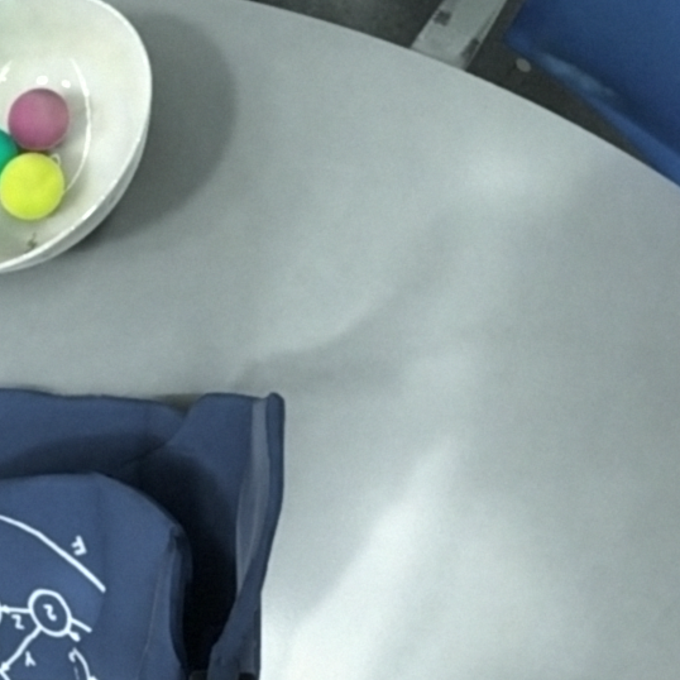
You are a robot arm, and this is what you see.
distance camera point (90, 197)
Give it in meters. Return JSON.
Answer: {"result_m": 0.288}
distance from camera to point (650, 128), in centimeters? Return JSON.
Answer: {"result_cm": 59.0}
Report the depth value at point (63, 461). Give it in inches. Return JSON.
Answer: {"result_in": 11.2}
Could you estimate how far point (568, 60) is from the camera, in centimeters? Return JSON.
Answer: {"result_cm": 58.5}
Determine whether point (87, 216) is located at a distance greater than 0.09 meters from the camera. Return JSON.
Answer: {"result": true}
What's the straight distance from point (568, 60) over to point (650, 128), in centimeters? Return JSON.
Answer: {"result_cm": 13.4}
